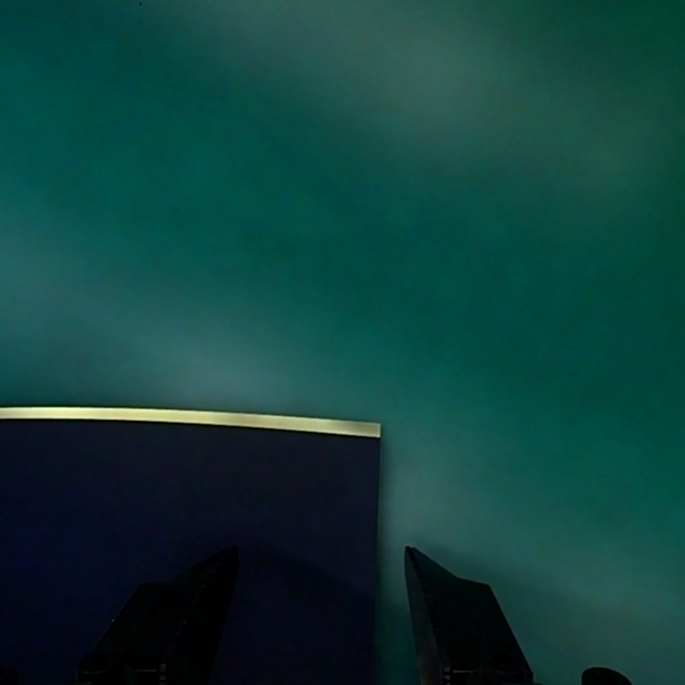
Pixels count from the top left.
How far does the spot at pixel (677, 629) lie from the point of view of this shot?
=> 161 mm.
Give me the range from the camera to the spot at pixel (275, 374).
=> 171 mm.
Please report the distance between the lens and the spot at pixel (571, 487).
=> 166 mm.
